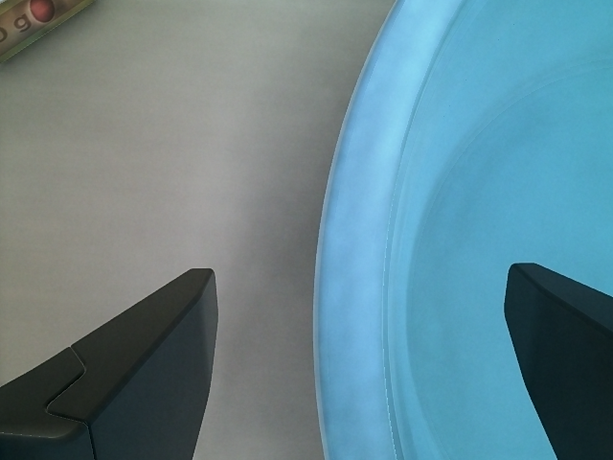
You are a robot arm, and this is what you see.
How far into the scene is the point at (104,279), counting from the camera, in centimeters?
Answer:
19.5 cm
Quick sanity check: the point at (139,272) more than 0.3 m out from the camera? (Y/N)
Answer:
N
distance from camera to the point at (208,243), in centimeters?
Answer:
20.1 cm
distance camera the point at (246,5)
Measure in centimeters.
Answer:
21.2 cm
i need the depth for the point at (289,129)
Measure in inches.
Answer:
8.2 in
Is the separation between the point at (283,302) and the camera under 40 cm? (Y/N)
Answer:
Y
